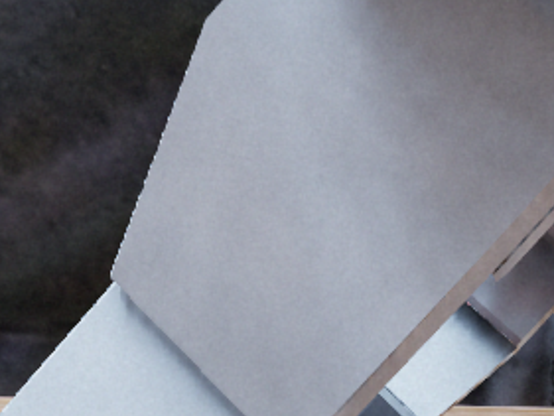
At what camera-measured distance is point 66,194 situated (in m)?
0.65

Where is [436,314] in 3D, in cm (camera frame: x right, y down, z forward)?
(0.9, 0.6, 4.8)

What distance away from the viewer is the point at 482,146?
1.77 inches

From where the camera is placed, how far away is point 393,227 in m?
0.05

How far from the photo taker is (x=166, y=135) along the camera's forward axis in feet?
0.18

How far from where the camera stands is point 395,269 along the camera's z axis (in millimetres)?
47

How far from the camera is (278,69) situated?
4.9 cm

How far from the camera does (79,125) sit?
0.66 m

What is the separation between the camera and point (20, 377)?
2.018 ft

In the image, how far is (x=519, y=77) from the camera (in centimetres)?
4.5

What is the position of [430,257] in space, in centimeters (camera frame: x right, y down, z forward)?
(0.8, 0.3, 4.5)

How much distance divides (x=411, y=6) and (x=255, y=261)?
1.7 centimetres

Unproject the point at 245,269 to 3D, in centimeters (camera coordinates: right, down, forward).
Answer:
(-0.2, 0.4, 5.3)
